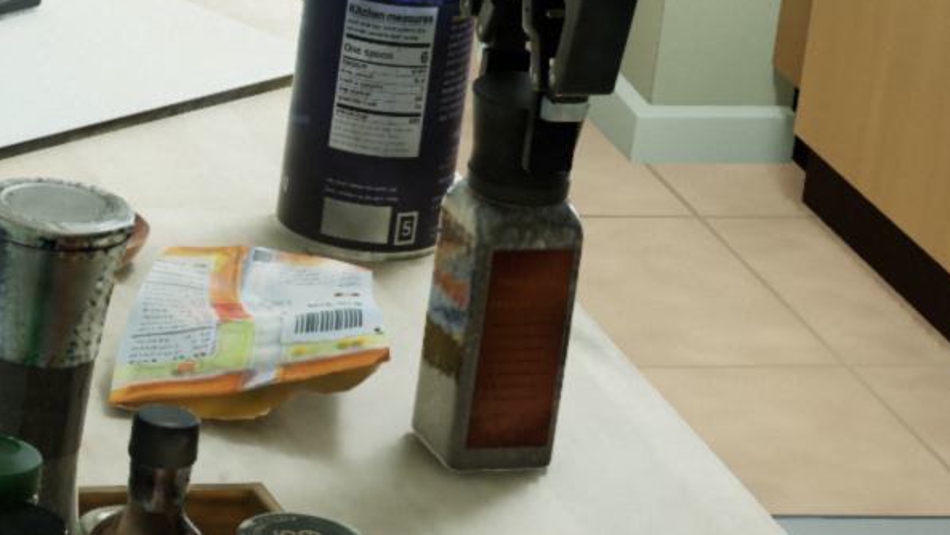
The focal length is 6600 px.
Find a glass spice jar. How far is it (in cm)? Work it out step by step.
Position in the image: (479, 426)
Edges: (434, 263), (576, 283)
Apparent size = √((576 − 434)² + (283 − 263)²) = 143 px
True size ≈ 6.8 cm
Distance = focal length × true size ÷ apparent size = 6600 × 6.8 ÷ 143 = 313.8 cm
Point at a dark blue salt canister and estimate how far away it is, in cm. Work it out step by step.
Position in the image: (358, 69)
Edges: (291, 85), (464, 107)
Apparent size = √((464 − 291)² + (107 − 85)²) = 174 px
True size ≈ 8.4 cm
Distance = focal length × true size ÷ apparent size = 6600 × 8.4 ÷ 174 = 318.6 cm
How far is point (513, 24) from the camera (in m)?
2.954
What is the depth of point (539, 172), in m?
2.911
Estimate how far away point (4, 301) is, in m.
2.622
